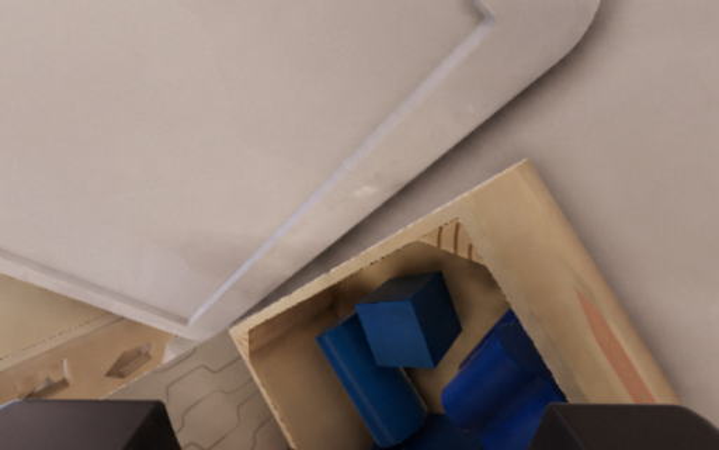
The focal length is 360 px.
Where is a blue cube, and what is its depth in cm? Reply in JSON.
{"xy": [405, 339], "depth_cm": 14.2}
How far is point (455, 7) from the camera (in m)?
0.10
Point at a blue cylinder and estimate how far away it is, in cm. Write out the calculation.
Position in the image: (378, 387)
Endpoints: (338, 319), (408, 436)
Span in the image = sqrt((408 - 338)**2 + (436 - 319)**2) = 136 px
Actual span ~ 6.0 cm
Distance from the camera = focal length * actual span / span in the image = 360 * 6.0 / 136 = 15.9 cm
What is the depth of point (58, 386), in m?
0.29
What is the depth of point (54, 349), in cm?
25.7
